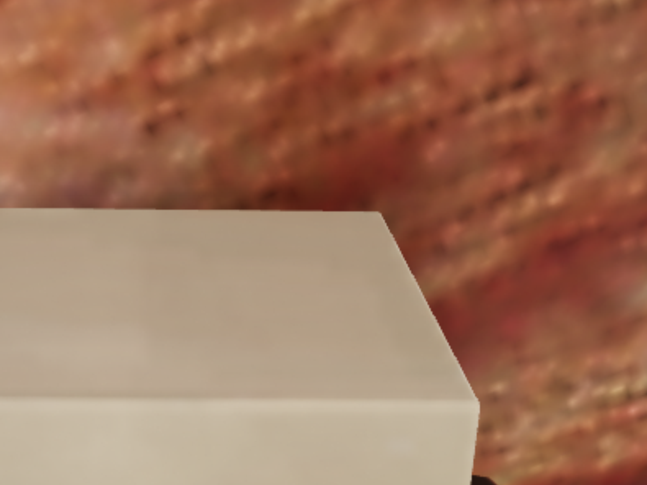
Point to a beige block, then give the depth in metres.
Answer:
(72, 466), 0.111 metres

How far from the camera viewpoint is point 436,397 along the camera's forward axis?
0.375 ft

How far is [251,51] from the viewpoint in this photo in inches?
7.36

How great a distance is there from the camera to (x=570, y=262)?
206mm

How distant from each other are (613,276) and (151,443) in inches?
4.65

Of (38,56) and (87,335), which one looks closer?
(87,335)

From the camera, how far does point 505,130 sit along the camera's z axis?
7.74 inches

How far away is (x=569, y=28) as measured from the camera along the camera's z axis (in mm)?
192

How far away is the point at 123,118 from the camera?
0.616 ft

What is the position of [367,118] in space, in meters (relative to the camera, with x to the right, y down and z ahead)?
(0.007, -0.020, 0.193)

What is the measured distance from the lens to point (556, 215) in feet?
0.666

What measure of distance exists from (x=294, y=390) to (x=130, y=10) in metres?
0.090

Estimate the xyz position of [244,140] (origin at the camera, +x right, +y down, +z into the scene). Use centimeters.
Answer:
(-1.3, -1.7, 19.2)

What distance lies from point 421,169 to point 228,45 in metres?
0.039

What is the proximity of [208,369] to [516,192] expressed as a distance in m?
0.097

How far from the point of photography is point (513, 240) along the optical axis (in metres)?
0.203
